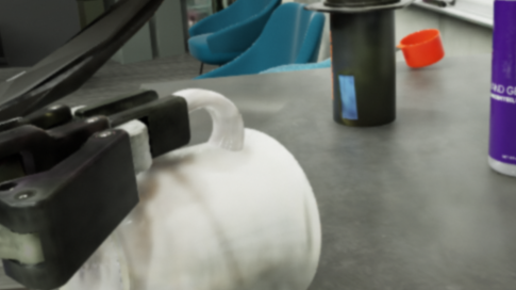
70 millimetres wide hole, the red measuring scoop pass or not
yes
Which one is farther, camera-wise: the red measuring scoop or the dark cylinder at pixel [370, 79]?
the red measuring scoop
